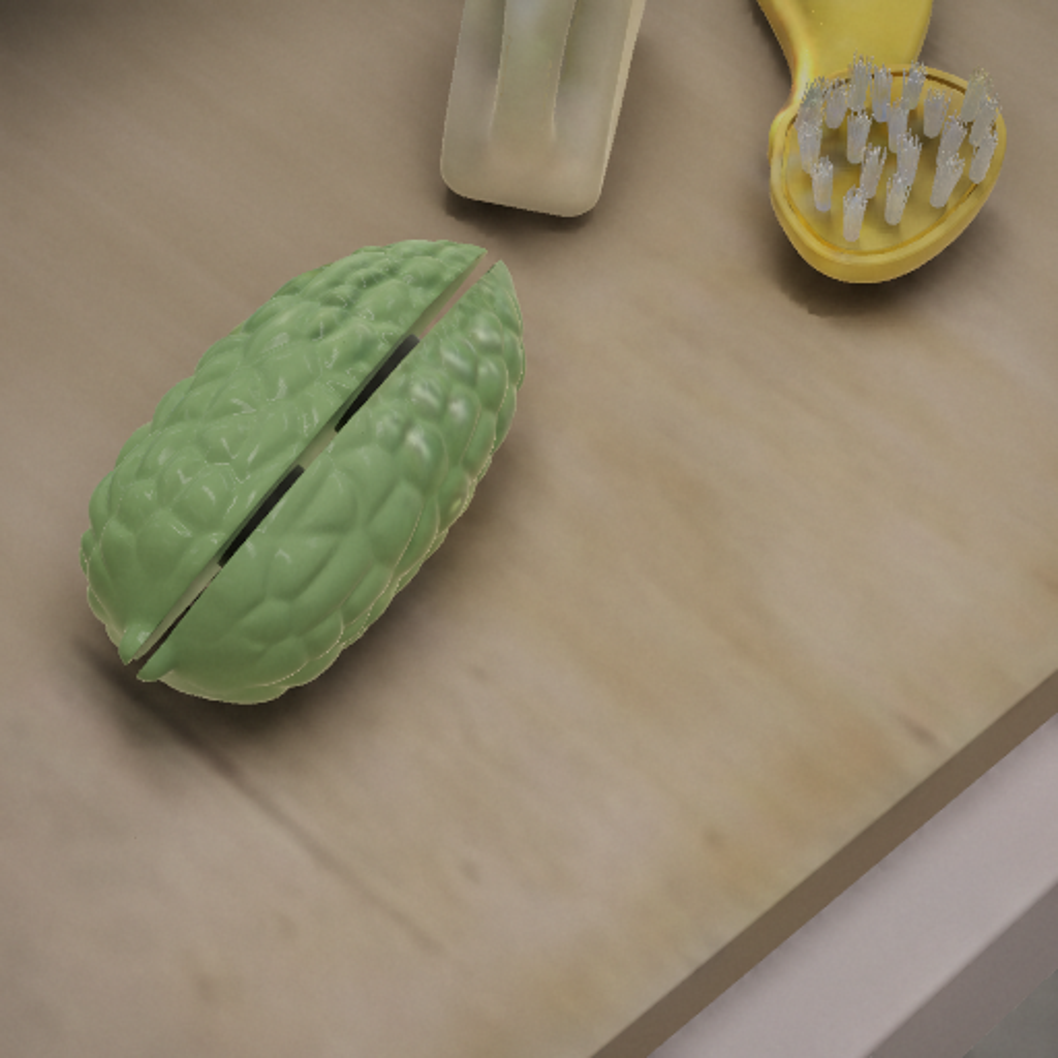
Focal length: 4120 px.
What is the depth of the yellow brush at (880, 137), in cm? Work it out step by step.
True span ≈ 3.8 cm
Opposite edges: (769, 144), (1005, 131)
Apparent span = sqrt((1005 - 769)^2 + (144 - 131)^2) = 236 px
Distance = focal length * true span / apparent span = 4120 * 3.8 / 236 = 66.3 cm
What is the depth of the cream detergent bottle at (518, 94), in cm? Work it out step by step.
True span ≈ 2.8 cm
Opposite edges: (450, 83), (619, 111)
Apparent span = sqrt((619 - 450)^2 + (111 - 83)^2) = 171 px
Distance = focal length * true span / apparent span = 4120 * 2.8 / 171 = 67.5 cm
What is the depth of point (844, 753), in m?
0.589
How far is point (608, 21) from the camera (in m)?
0.647
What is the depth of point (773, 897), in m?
0.570
